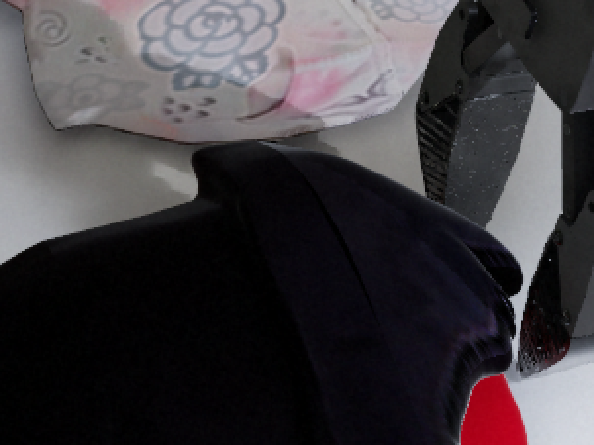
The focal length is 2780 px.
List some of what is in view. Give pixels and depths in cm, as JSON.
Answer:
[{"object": "black folded shirt", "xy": [263, 389], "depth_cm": 81.6}]

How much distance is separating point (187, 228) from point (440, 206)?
8.4 centimetres

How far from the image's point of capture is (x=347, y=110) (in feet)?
3.18

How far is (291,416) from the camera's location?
0.81 m

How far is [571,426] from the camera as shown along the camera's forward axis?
884mm

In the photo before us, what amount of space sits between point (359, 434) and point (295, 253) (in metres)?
0.06

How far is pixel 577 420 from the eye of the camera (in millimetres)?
885

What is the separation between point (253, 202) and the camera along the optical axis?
84.7 centimetres

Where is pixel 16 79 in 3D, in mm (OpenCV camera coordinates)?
(-100, -51, 997)

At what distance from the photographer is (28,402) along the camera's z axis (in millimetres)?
824

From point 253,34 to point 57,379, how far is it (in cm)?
21.2

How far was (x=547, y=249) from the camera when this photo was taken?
0.84 metres

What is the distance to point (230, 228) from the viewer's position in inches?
33.43

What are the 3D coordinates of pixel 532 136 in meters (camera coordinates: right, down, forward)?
(0.082, -0.030, 0.968)

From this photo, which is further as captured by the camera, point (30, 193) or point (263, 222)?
point (30, 193)

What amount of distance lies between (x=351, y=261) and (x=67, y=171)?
0.17m

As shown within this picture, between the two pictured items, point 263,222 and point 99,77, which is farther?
point 99,77
